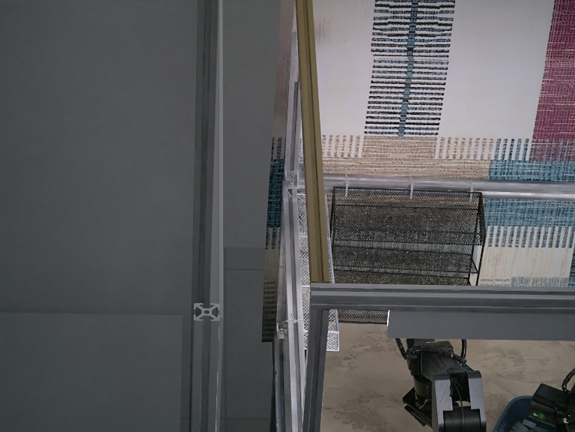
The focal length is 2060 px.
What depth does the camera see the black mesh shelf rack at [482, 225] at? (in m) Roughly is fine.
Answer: 4.3 m.
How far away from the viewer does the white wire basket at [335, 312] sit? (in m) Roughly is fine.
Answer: Close to 4.0 m.
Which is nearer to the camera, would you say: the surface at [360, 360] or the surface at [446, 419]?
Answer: The surface at [446, 419] is closer.
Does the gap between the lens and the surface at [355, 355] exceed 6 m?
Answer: no
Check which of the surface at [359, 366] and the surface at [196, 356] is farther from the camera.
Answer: The surface at [359, 366], by depth.
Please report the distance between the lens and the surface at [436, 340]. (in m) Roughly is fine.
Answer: The camera is 4.6 m from the surface at [436, 340].
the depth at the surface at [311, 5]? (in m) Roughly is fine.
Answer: Close to 3.8 m.
